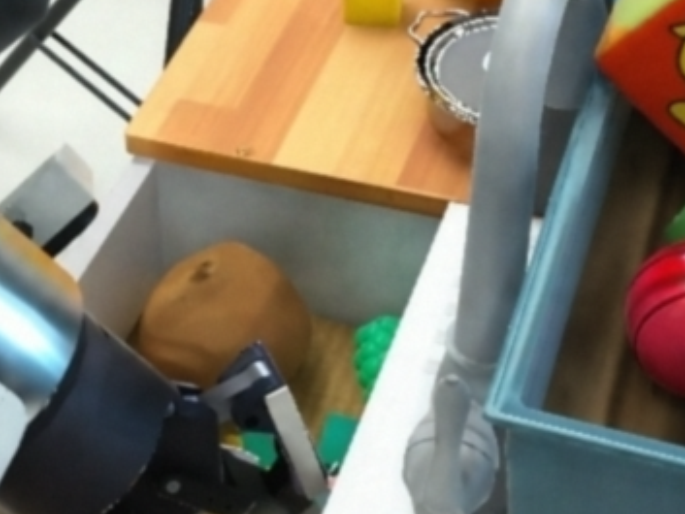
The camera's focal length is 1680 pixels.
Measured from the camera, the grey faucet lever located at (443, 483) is 565 millimetres away.
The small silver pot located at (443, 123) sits 799 millimetres from the camera.
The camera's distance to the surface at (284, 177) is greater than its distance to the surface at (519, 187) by 258 millimetres.
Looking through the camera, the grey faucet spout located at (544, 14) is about 521 millimetres away.
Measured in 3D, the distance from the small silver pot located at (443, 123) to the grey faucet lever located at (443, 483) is 272 millimetres.
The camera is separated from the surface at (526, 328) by 472 millimetres.
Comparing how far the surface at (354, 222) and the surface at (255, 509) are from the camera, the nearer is the surface at (255, 509).
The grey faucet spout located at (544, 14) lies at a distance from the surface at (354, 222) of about 299 millimetres.
